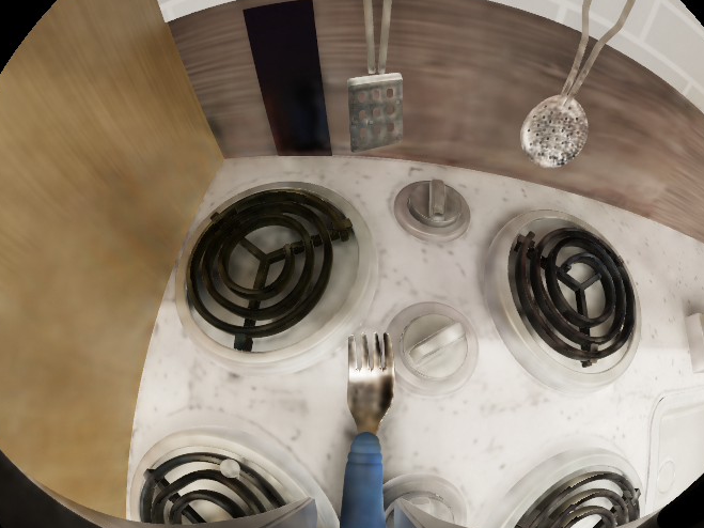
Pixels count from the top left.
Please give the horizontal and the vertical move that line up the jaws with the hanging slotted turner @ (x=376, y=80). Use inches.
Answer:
right by 0 inches and up by 7 inches
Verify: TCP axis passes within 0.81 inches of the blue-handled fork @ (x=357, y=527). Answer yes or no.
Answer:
no
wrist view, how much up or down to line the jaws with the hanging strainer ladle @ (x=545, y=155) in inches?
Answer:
up by 6 inches
